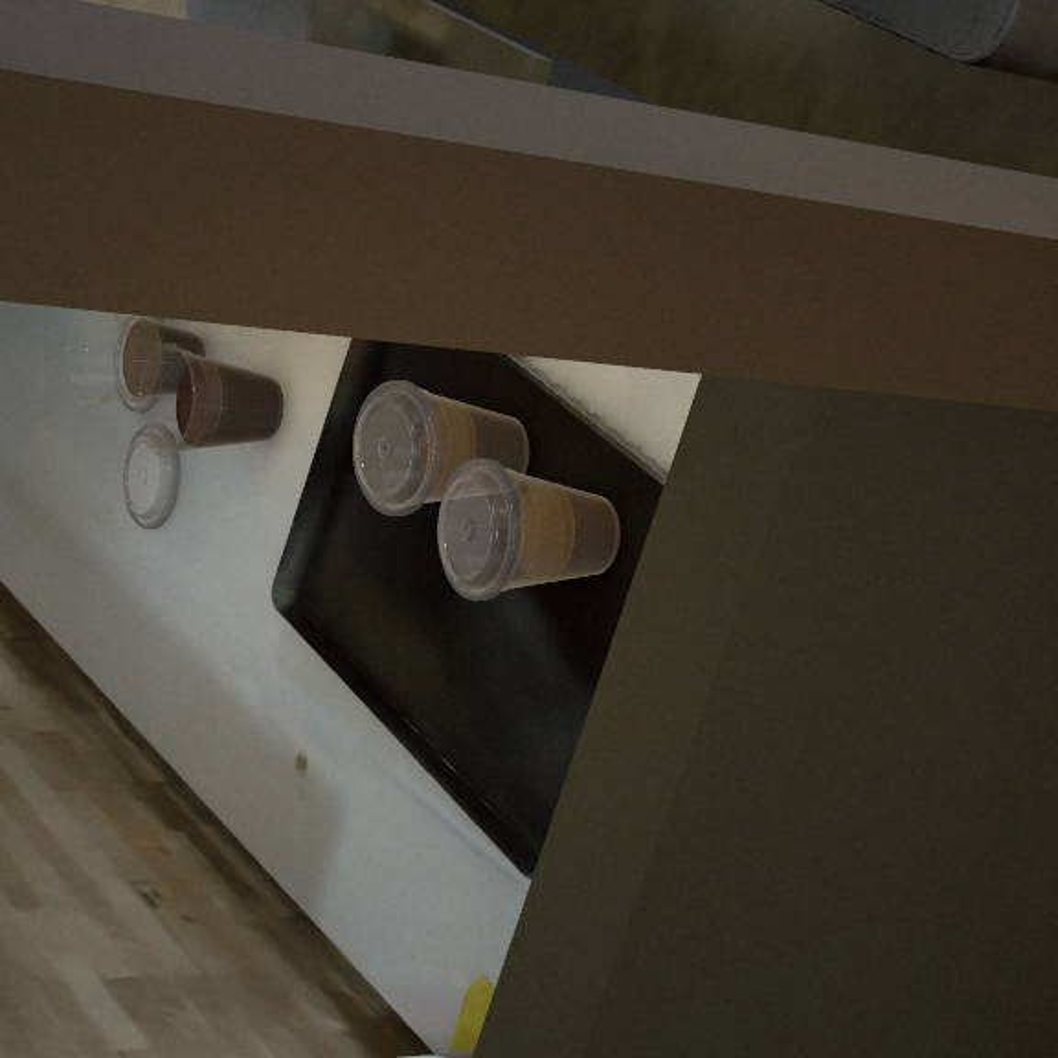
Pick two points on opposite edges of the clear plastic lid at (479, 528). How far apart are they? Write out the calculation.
Real size ≈ 9.3 cm
Opposite edges: (479, 459), (479, 600)
Apparent size = 600 - 459 = 141 px
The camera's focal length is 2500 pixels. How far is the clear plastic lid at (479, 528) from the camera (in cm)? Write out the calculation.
Depth = focal length × real size / apparent size = 2500 × 9.3 / 141 = 164.9 cm
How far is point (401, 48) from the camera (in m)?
2.137
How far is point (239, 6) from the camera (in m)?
1.746
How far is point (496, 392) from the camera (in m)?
1.801
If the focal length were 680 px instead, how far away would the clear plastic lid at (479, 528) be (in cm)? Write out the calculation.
Depth = focal length × real size / apparent size = 680 × 9.3 / 141 = 44.9 cm
